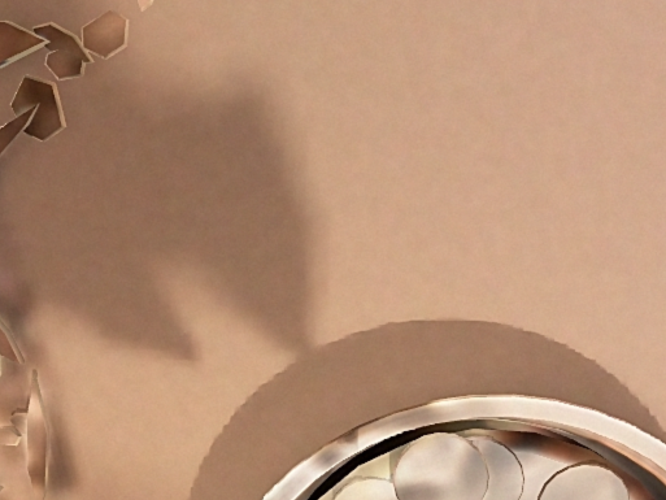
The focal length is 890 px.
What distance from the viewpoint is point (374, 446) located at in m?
0.240

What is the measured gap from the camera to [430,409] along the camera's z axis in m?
0.211

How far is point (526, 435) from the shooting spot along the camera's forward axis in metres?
0.228

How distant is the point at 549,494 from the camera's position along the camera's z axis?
22.7 cm

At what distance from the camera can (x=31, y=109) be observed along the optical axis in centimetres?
22.9

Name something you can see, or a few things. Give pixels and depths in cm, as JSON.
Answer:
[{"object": "coin", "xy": [456, 485], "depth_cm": 22.5}]

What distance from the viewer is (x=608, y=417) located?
0.691 feet
